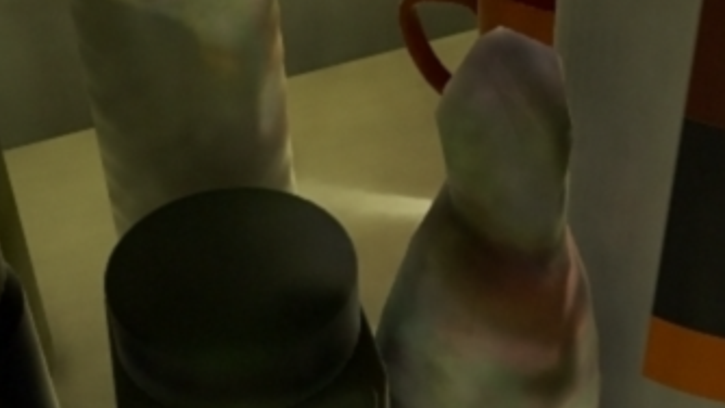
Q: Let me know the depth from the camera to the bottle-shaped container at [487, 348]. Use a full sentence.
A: In camera coordinates, the bottle-shaped container at [487, 348] has a depth of 0.332 meters.
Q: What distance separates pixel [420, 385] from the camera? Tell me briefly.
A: The camera's distance to pixel [420, 385] comes out to 0.346 meters.
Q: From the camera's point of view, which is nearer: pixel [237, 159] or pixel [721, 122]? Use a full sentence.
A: Comparing pixel [237, 159] and pixel [721, 122], the smaller distance from the camera belongs to pixel [721, 122].
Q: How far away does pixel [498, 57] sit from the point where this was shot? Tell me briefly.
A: Pixel [498, 57] has a depth from the camera of 0.302 meters.
